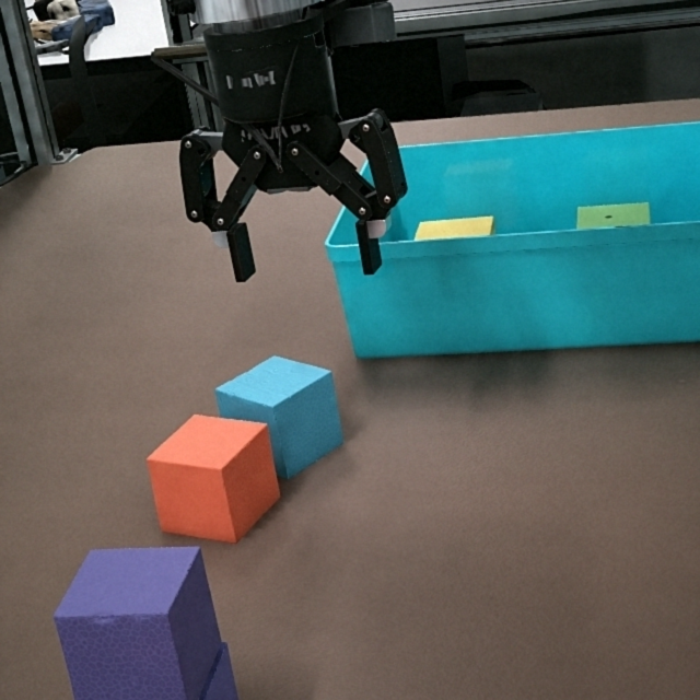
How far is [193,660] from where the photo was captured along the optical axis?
27.38 inches

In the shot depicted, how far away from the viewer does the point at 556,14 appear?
224.9 cm

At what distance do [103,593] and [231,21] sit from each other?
366 millimetres

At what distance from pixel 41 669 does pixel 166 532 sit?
14.8 cm

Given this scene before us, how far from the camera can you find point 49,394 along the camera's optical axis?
1.186 meters

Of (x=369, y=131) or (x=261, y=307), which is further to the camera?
(x=261, y=307)

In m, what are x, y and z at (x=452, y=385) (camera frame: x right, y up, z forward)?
(0.079, -0.027, 1.097)

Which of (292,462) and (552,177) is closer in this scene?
(292,462)

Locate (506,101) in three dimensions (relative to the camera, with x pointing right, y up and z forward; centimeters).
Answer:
(30.2, 47.8, 274.4)

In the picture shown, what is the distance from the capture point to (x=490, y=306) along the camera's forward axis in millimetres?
1116

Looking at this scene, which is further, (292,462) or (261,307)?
(261,307)

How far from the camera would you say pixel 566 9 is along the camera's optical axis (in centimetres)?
224.3

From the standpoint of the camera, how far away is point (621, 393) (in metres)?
1.048

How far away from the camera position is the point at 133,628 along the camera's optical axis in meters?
0.671

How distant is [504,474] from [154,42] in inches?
64.64

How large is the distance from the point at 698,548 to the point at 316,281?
0.556 m

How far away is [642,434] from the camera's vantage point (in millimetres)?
990
